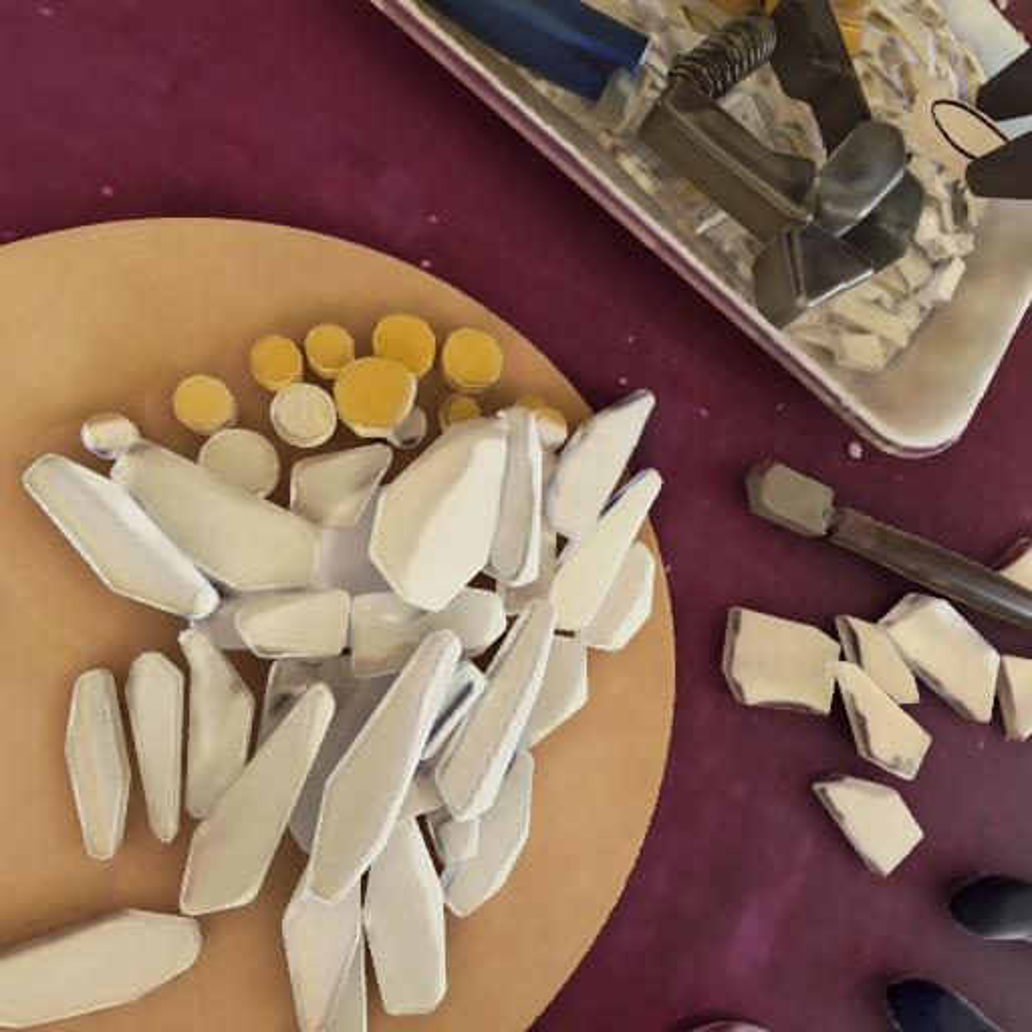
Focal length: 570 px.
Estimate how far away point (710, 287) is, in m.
0.147
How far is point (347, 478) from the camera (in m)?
0.126
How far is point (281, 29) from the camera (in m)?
0.146
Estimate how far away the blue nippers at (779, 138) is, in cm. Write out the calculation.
Actual span ~ 7.3 cm
Opposite edges: (711, 32), (868, 279)
Span in pixels = sqrt((868 - 711)**2 + (279 - 32)**2) = 293 px
Distance = focal length * actual span / span in pixels = 570 * 7.3 / 293 = 14.2 cm
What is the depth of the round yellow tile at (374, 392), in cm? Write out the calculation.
Actual span ~ 1.9 cm
Opposite edges: (344, 422), (403, 364)
Span in pixels = sqrt((403 - 344)**2 + (422 - 364)**2) = 83 px
Distance = focal length * actual span / span in pixels = 570 * 1.9 / 83 = 13.0 cm
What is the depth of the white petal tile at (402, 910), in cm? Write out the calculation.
Actual span ~ 3.9 cm
Opposite edges: (399, 822), (407, 1013)
Span in pixels = sqrt((407 - 399)**2 + (1013 - 822)**2) = 191 px
Distance = focal length * actual span / span in pixels = 570 * 3.9 / 191 = 11.6 cm
